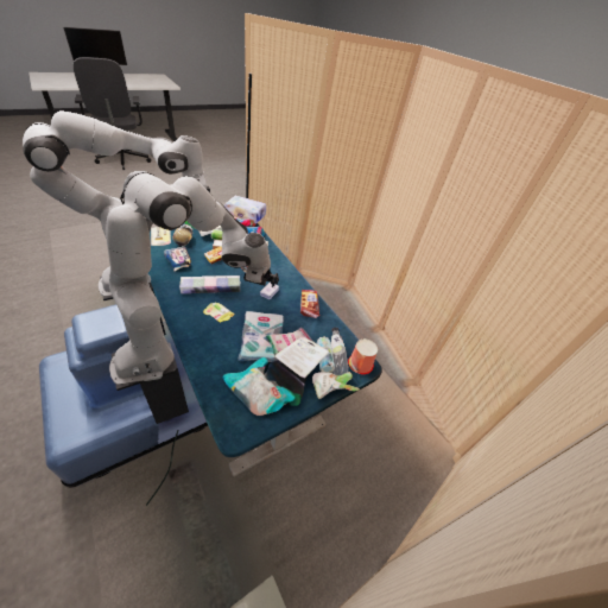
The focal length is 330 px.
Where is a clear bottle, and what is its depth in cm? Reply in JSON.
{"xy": [340, 362], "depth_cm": 130.0}
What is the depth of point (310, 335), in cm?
147.1
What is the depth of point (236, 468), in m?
1.704
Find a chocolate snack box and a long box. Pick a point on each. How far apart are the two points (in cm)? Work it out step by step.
Chocolate snack box: pixel (308, 296), depth ≈ 159.6 cm
Long box: pixel (228, 280), depth ≈ 161.1 cm
Offset across the image ≈ 39.5 cm
Depth offset = 161.1 - 159.6 = 1.5 cm
Distance = sqrt(offset across the image^2 + depth offset^2) = sqrt(39.5^2 + 1.5^2) = 39.5 cm
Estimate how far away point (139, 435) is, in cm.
146.9
